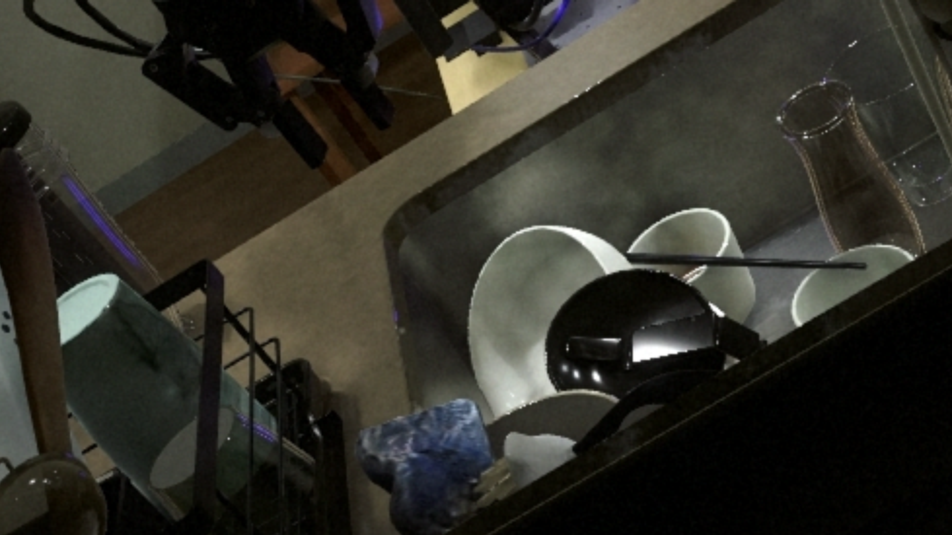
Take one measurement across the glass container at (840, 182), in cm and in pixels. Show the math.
True span ≈ 5.0 cm
Edges: (815, 195), (881, 162)
Apparent span = √((881 − 815)² + (195 − 162)²) = 74 px
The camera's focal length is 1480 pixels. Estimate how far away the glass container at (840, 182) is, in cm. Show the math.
Distance from the camera = focal length × true span / apparent span = 1480 × 5.0 / 74 = 100.0 cm
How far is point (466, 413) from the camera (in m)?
0.76
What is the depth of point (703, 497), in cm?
60.8
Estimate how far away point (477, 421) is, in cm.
75.6
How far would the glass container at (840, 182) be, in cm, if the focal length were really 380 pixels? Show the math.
Distance from the camera = focal length × true span / apparent span = 380 × 5.0 / 74 = 25.7 cm
